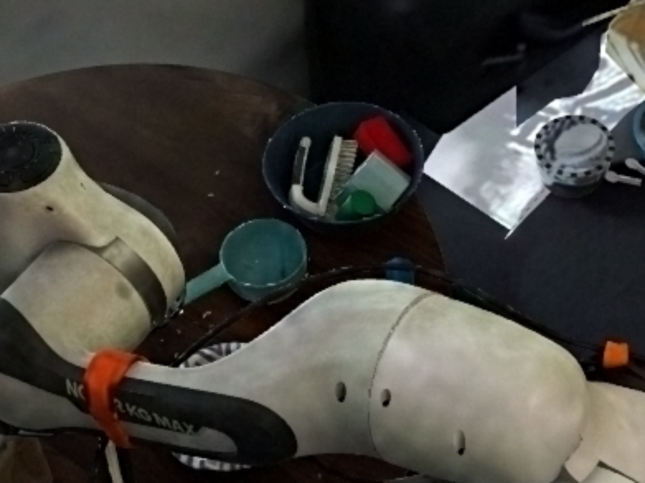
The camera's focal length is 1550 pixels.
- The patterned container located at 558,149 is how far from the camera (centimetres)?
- 268 cm.
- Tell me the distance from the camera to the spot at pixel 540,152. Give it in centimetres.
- 259 cm.
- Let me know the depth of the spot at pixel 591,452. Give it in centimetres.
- 94 cm.
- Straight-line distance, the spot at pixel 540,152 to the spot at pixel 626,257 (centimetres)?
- 22 cm.
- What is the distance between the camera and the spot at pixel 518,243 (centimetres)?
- 257 cm.
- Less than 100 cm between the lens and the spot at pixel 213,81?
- No.
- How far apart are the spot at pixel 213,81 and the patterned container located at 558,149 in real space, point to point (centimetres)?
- 97 cm.
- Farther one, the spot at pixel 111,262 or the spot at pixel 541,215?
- The spot at pixel 541,215.
